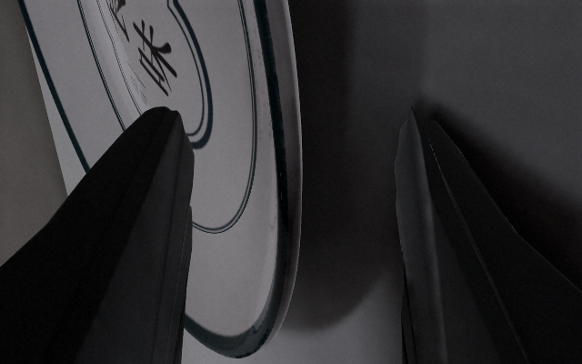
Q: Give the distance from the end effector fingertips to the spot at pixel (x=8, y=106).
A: Approx. 41.9 cm.
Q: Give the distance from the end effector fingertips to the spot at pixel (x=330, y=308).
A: Approx. 4.4 cm.
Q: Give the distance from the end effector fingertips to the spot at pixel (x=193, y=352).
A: Approx. 20.7 cm.
